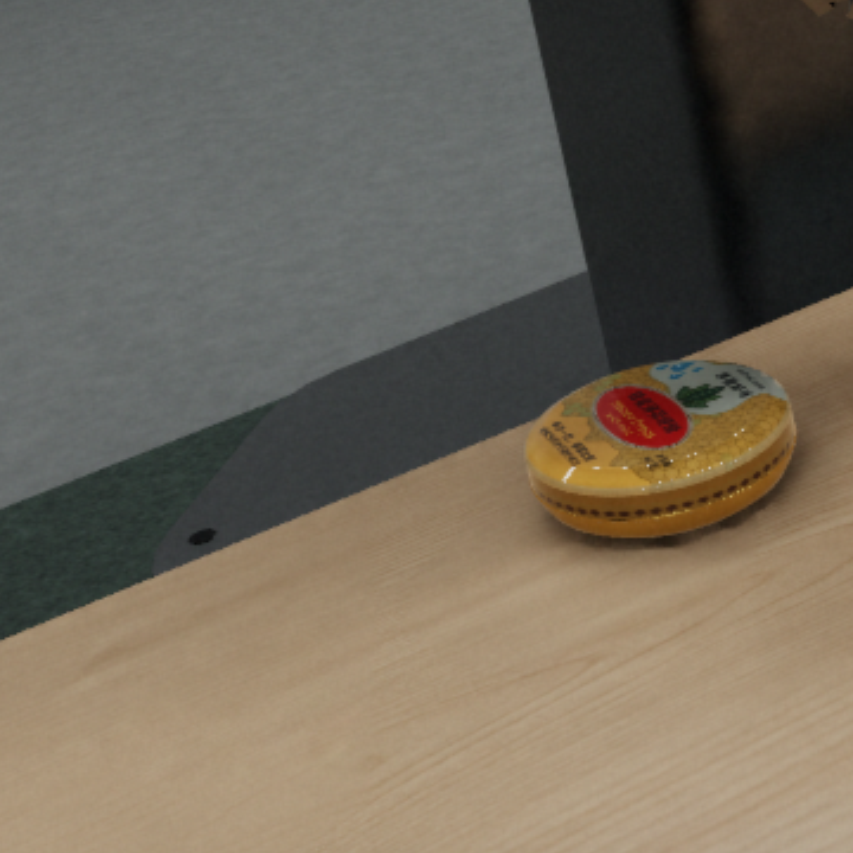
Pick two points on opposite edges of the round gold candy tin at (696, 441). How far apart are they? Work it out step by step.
Physical size ~ 7.0 cm
Endpoints: (528, 475), (793, 423)
Apparent size = sqrt((793 - 528)**2 + (475 - 423)**2) = 270 px
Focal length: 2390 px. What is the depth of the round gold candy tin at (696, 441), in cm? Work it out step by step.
Depth = focal length * physical size / apparent size = 2390 * 7.0 / 270 = 62.0 cm
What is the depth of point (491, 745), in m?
0.54
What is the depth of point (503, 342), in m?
1.15
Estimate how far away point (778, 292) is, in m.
0.85
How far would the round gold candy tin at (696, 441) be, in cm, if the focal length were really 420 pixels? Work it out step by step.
Depth = focal length * physical size / apparent size = 420 * 7.0 / 270 = 10.9 cm
